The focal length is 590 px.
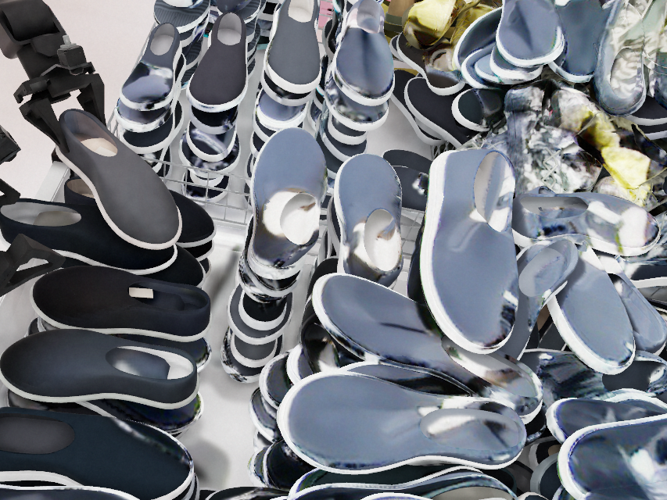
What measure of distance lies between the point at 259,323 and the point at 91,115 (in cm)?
38.5

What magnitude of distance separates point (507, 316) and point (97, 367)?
494mm

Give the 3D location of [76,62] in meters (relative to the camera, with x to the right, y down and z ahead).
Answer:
(-0.327, -0.238, 0.732)

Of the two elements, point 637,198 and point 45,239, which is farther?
point 637,198

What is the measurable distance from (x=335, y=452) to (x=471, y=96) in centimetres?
85.2

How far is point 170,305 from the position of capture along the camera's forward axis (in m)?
0.810

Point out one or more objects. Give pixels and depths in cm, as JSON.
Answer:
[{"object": "dark grey slipper", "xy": [291, 73], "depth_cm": 95.7}]

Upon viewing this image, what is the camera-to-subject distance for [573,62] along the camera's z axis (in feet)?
3.508

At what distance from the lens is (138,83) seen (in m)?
1.032

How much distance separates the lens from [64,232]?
0.806 m

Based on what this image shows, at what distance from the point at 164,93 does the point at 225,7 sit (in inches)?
10.49

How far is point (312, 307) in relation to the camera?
79.0cm

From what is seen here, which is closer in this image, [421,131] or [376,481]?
[376,481]

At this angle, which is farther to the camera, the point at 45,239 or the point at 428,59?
the point at 428,59

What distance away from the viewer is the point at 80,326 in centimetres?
78.5

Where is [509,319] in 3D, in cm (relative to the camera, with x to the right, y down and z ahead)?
(20.1, 7.9, 68.3)

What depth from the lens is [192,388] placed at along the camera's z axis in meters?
0.754

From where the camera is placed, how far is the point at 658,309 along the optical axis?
3.454 ft
